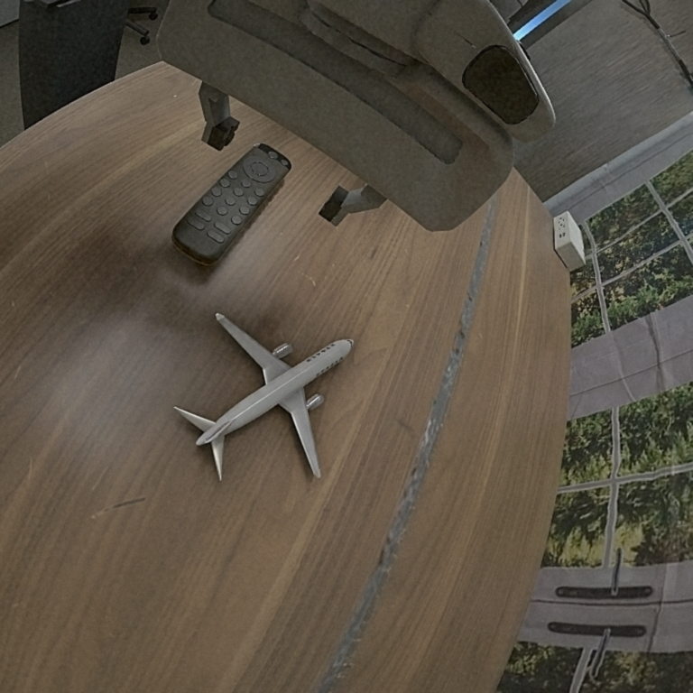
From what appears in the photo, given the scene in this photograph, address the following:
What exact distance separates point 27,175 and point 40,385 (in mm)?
170

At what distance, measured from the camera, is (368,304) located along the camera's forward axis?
324 millimetres

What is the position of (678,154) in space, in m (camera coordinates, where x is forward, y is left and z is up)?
(0.484, -0.759, 0.439)

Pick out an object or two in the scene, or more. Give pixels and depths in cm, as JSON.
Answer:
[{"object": "white power outlet box", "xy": [572, 248], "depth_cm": 63.6}, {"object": "black remote", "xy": [259, 165], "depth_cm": 27.5}, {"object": "toy airplane", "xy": [280, 376], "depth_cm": 23.8}]

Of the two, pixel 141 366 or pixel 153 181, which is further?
pixel 153 181

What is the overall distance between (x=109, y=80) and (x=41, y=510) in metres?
0.705

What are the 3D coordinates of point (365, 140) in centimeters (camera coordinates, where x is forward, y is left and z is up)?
(15.4, -0.9, 10.0)

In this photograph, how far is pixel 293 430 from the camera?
25.1 centimetres

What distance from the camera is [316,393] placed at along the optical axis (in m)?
0.260

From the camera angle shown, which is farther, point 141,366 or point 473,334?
point 473,334

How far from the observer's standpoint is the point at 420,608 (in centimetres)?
25.8

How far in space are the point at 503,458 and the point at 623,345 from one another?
1.040 ft

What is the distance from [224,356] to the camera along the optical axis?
23.9cm

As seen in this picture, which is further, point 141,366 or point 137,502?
point 141,366

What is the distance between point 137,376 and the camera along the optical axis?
7.96 inches

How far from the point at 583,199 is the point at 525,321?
1.724 ft

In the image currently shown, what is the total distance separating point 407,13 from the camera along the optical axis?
8.3 centimetres

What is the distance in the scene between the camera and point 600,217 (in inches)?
26.87
